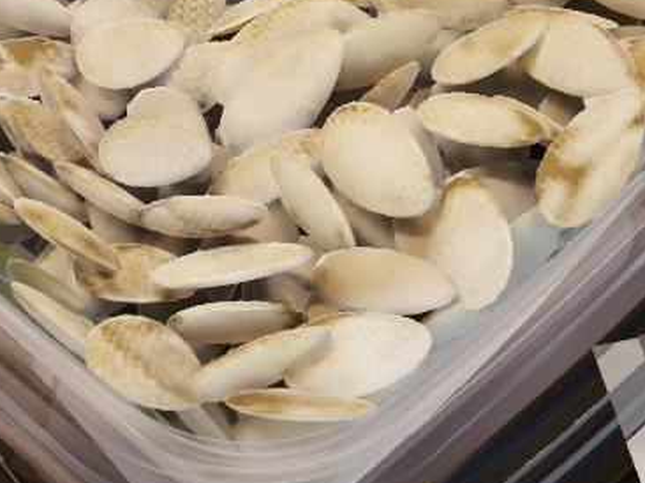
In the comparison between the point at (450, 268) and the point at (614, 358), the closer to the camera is the point at (450, 268).
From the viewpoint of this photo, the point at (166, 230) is 17.3 centimeters away.
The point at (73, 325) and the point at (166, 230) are 1.8 centimeters apart.
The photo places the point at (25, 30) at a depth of 20.2 centimeters.
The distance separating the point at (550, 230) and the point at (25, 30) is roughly 8.2 centimeters.
